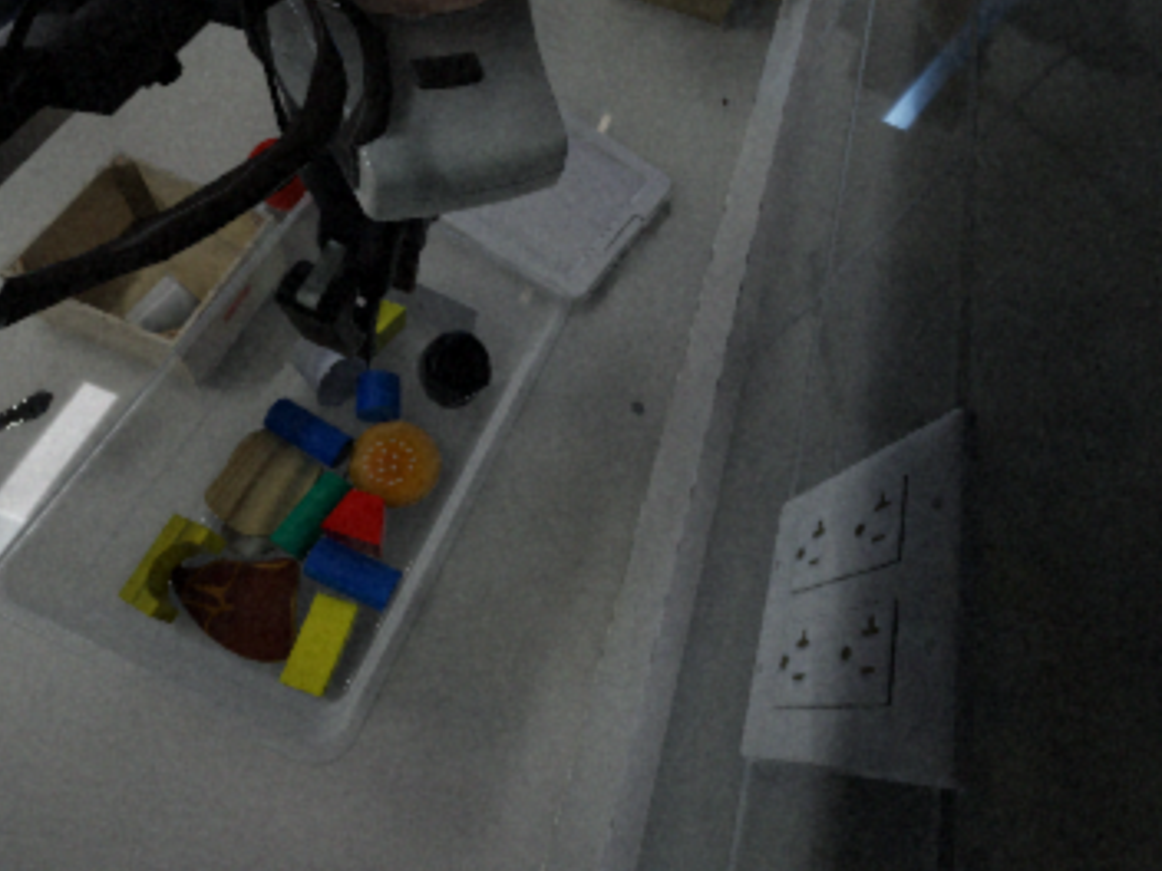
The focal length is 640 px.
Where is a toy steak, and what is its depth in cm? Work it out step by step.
Location: (269, 625)
Edge pixels: (184, 610), (296, 610)
Size in pixels = 296 - 184 = 112 px
Actual size ≈ 7.0 cm
Distance from the camera = focal length × actual size / size in pixels = 640 × 7.0 / 112 = 40.0 cm
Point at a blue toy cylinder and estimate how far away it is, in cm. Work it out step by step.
Location: (358, 575)
Edge pixels: (310, 554), (394, 593)
Size in pixels = √((394 - 310)² + (593 - 554)²) = 93 px
Actual size ≈ 6.2 cm
Distance from the camera = focal length × actual size / size in pixels = 640 × 6.2 / 93 = 42.7 cm
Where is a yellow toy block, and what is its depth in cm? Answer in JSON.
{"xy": [325, 628], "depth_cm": 42.2}
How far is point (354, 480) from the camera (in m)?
0.469
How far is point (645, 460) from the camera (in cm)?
54.0
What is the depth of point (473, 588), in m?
0.471
